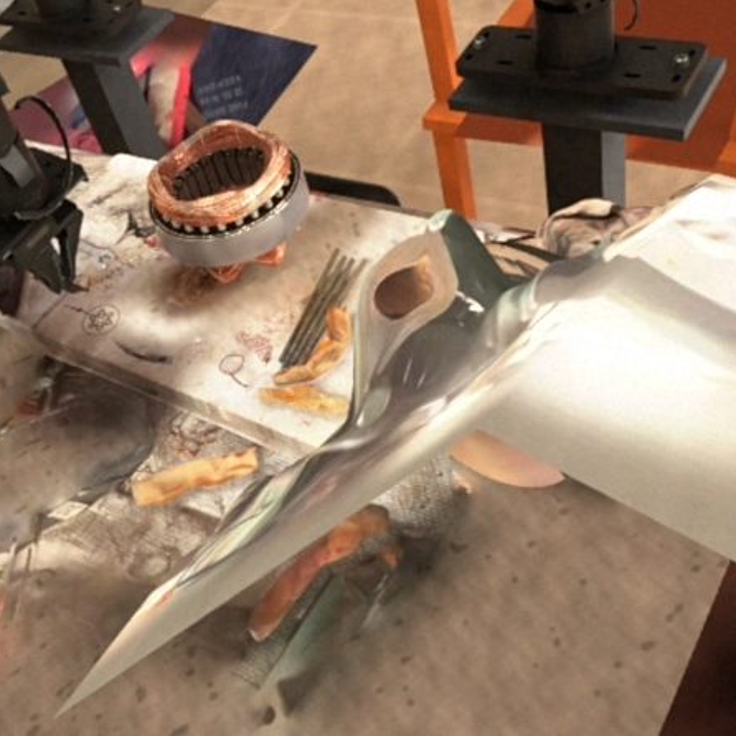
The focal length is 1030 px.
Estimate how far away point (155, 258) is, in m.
0.898
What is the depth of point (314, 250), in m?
0.849
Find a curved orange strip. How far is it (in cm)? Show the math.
Position in the image: (188, 477)
Edges: (133, 497), (255, 456)
Size in pixels = sqrt((255 - 133)**2 + (497 - 456)**2) = 129 px
True size ~ 9.2 cm
Distance from the camera = focal length * true size / size in pixels = 1030 * 9.2 / 129 = 73.5 cm
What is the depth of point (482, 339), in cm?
48.8
